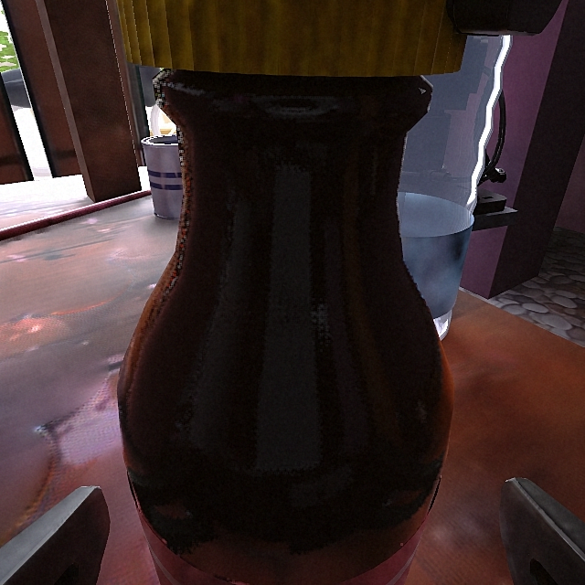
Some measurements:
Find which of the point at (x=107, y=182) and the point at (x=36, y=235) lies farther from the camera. The point at (x=107, y=182)
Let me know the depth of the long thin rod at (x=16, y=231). 32.3 cm
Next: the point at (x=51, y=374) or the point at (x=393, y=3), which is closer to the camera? The point at (x=393, y=3)
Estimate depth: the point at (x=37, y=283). 25.8 cm
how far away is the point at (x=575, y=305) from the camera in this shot 158.7 cm
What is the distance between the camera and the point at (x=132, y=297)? 24.3 cm
